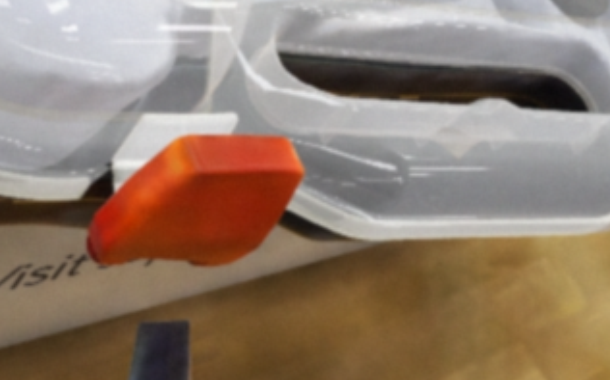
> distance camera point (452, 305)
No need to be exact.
48 centimeters
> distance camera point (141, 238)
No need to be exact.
21 centimeters
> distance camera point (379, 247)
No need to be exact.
47 centimeters
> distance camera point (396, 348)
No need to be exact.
45 centimeters
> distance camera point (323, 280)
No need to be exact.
45 centimeters
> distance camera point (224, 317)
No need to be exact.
42 centimeters
